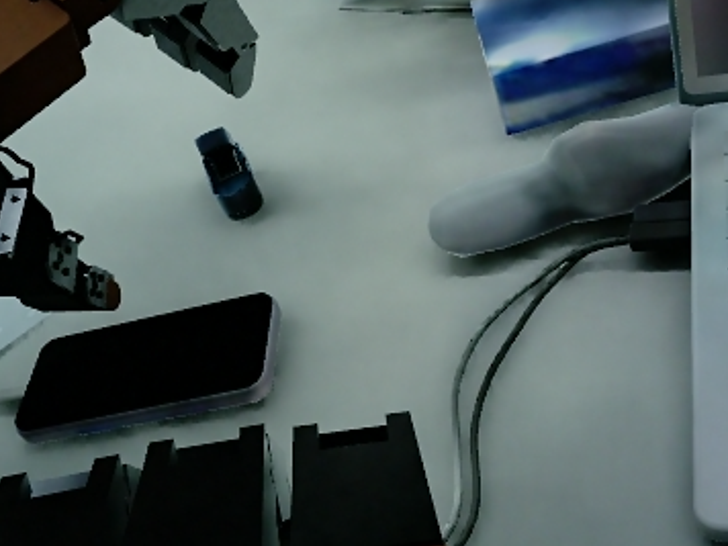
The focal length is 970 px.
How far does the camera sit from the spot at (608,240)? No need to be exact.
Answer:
About 50 centimetres
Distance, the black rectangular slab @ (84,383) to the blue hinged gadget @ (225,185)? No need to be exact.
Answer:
About 18 centimetres
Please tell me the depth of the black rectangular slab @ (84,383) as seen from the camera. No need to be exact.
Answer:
About 55 centimetres
